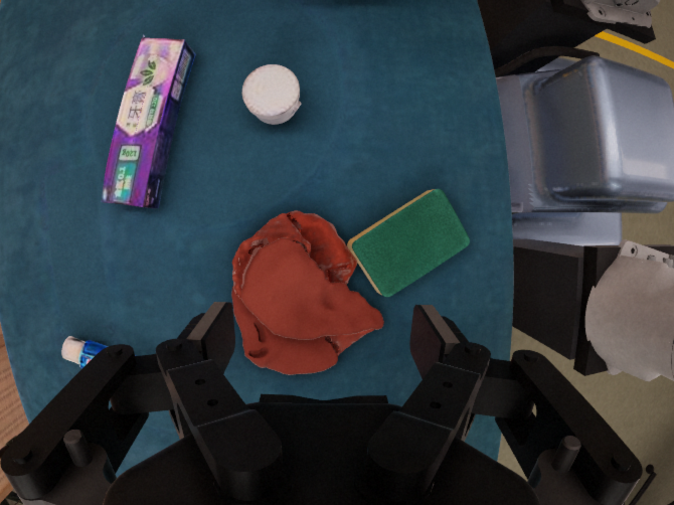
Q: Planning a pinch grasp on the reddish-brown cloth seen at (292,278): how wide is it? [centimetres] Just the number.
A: 13.6
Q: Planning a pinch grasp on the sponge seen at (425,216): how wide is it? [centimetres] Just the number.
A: 7.0
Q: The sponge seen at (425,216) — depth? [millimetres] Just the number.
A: 356
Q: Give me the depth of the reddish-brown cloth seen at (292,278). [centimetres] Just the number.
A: 35.0
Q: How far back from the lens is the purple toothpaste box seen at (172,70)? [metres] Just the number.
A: 0.314
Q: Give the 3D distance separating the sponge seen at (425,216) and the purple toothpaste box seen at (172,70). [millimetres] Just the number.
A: 300
